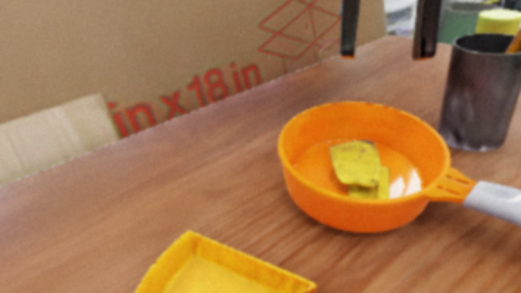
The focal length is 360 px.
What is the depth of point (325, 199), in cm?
16.2
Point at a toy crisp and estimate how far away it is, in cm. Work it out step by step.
Position in the image: (367, 168)
Edges: (334, 170), (379, 161)
Span in pixels = sqrt((379 - 334)^2 + (170 - 161)^2) = 46 px
Physical span ≈ 2.5 cm
Depth = focal length * physical span / span in pixels = 360 * 2.5 / 46 = 19.6 cm
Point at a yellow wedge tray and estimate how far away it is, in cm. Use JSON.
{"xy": [205, 276], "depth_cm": 15.9}
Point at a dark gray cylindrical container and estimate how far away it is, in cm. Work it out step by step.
Position in the image: (490, 94)
Edges: (467, 151), (496, 34)
Span in pixels = sqrt((496 - 467)^2 + (151 - 34)^2) = 121 px
Physical span ≈ 7.5 cm
Depth = focal length * physical span / span in pixels = 360 * 7.5 / 121 = 22.3 cm
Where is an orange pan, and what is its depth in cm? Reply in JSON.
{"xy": [314, 139], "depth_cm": 22.5}
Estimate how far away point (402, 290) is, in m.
0.15
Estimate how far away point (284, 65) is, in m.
0.41
